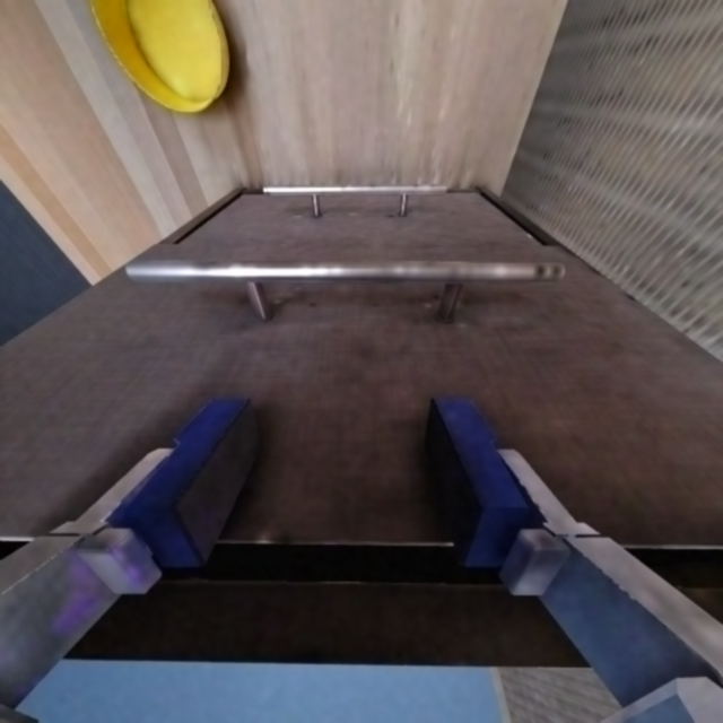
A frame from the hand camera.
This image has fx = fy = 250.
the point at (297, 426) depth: 9.0 centimeters.
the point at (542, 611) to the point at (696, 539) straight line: 4.5 centimeters.
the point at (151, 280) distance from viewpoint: 11.7 centimeters.
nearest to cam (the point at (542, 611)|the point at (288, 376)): The point at (542, 611).
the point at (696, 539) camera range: 6.6 centimeters.
